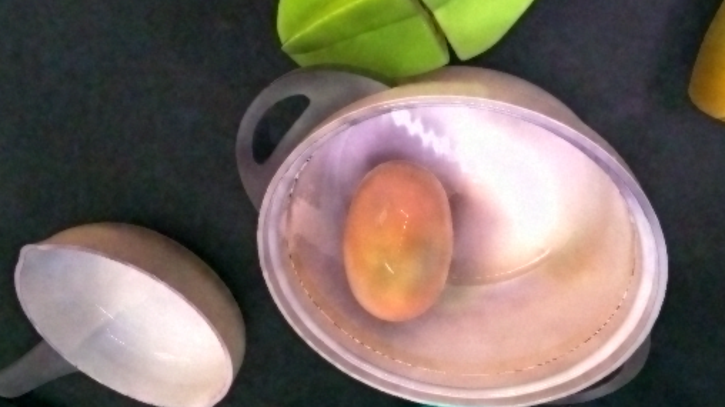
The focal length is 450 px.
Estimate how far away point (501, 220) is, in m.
0.179
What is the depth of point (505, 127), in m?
0.160
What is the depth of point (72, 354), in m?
0.247
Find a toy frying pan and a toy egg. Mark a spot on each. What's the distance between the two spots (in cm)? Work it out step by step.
Toy frying pan: pixel (97, 317), depth ≈ 25.8 cm
Toy egg: pixel (401, 202), depth ≈ 14.4 cm
Gap across the image ≈ 18.7 cm
Depth gap = 25.8 - 14.4 = 11.4 cm
Total distance = √(gap across the image² + depth gap²) = √(18.7² + 11.4²) = 21.9 cm
